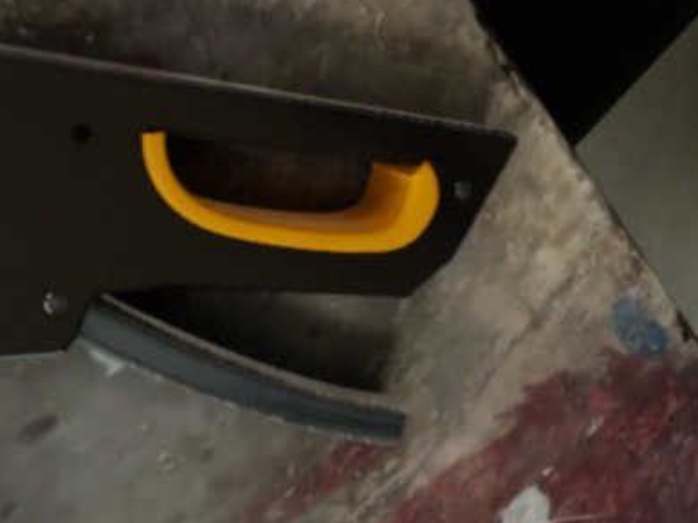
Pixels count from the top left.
Relative to the camera, the staple gun @ (60, 141) sits at a depth of 24.4 cm.
Of the two, the spot at pixel (408, 253) and the spot at pixel (689, 103), the farther is the spot at pixel (689, 103).
Of the spot at pixel (415, 482) and the spot at pixel (36, 397), the lower depth value goes to the spot at pixel (36, 397).
